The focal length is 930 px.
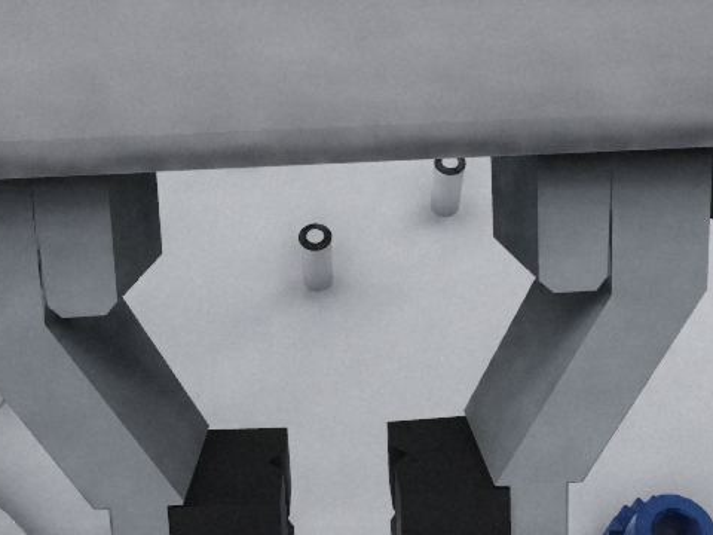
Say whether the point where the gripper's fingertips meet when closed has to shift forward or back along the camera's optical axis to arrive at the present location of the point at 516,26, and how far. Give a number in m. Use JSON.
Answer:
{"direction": "back", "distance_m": 0.018}

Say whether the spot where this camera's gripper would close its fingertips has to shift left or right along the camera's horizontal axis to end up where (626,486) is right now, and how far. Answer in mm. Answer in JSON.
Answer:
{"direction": "right", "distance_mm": 55}

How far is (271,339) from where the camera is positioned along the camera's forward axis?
0.708ft

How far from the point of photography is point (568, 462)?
7.9 centimetres

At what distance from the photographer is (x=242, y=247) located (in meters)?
0.231

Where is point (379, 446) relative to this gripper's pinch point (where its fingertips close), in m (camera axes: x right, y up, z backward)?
(0.004, 0.014, -0.121)

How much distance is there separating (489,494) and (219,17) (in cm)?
4.5

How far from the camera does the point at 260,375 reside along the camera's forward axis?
8.30 inches

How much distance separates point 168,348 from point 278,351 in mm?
25

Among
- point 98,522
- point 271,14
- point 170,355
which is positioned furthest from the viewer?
point 170,355

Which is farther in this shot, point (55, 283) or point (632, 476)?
point (632, 476)

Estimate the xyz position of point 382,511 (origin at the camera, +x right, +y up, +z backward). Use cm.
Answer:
(0.5, -5.0, -19.3)

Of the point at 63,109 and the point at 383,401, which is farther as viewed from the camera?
the point at 383,401

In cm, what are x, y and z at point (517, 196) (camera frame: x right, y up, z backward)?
(1.4, 0.6, -8.1)

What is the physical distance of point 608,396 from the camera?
7.7 cm

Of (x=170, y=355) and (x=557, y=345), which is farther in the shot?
(x=170, y=355)

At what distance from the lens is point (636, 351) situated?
76mm

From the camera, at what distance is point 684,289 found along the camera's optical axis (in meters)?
0.075

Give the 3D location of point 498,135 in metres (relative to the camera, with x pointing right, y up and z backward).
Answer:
(0.010, 0.009, -0.066)

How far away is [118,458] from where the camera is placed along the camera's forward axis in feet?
0.253

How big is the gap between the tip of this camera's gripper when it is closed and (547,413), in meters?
0.043

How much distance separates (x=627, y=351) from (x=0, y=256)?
0.051m

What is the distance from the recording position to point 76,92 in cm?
6.3

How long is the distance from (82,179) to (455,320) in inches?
6.10

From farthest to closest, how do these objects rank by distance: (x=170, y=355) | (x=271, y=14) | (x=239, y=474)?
(x=170, y=355) → (x=239, y=474) → (x=271, y=14)

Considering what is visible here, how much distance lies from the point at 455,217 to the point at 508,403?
153 mm
